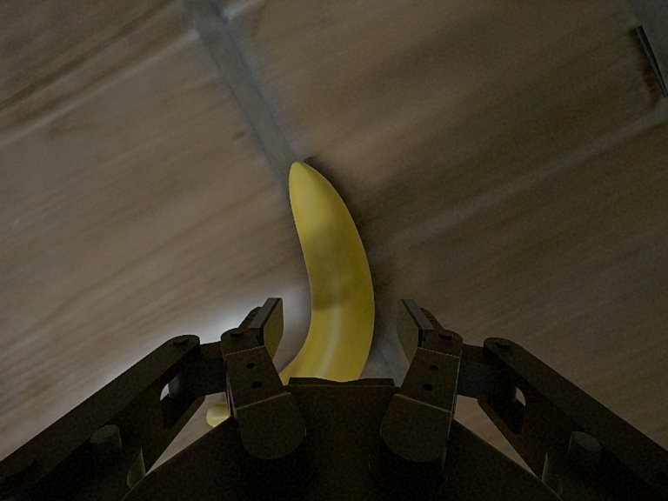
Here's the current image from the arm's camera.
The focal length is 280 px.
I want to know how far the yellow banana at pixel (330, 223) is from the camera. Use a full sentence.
The camera's distance to the yellow banana at pixel (330, 223) comes out to 14.8cm.
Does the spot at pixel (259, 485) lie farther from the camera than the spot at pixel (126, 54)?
No
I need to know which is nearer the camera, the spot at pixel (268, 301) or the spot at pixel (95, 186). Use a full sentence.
Weighing the spot at pixel (268, 301) against the spot at pixel (95, 186) for camera distance, the nearer is the spot at pixel (268, 301).
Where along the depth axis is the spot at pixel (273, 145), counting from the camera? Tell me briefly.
The spot at pixel (273, 145) sits 17.5cm from the camera.
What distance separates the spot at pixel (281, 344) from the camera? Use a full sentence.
The distance between the lens and the spot at pixel (281, 344) is 18.6cm.
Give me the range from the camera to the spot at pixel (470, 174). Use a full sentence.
From where the picture was taken, the spot at pixel (470, 174) is about 17.5cm away.
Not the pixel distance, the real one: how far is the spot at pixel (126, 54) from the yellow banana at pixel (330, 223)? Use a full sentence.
Taking depth into account, the spot at pixel (126, 54) and the yellow banana at pixel (330, 223) are 16.7cm apart.
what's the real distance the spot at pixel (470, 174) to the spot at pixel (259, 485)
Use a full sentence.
From the spot at pixel (470, 174) to the spot at pixel (259, 485) it is 18.3cm.
